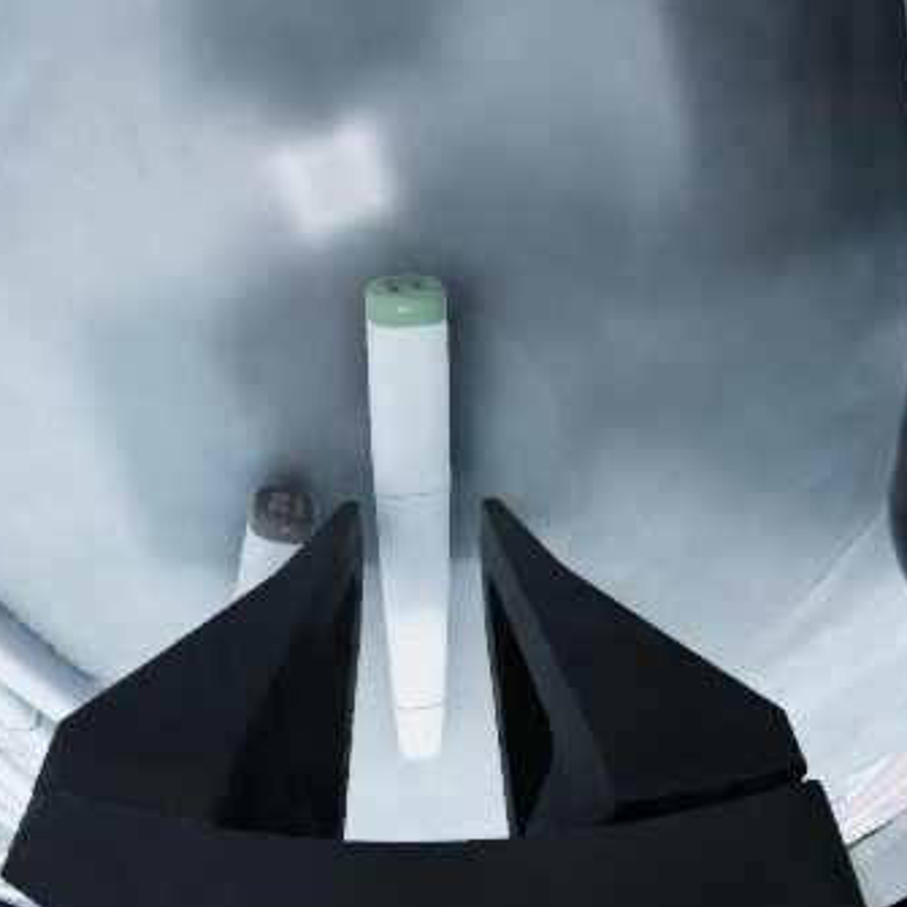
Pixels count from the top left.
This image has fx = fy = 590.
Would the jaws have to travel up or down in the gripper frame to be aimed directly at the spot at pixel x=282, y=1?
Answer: Up.
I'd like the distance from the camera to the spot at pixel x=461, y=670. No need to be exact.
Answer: 16 cm.
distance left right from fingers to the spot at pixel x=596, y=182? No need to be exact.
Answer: 3 cm to the right.
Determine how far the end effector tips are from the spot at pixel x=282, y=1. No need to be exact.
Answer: 10 cm.
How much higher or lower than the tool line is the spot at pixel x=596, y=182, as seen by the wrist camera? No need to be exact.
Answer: 6 cm up.
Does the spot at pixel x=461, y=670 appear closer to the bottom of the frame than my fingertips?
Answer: Yes.
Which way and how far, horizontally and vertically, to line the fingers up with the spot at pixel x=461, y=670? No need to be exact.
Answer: 1 cm to the right, then 7 cm down.
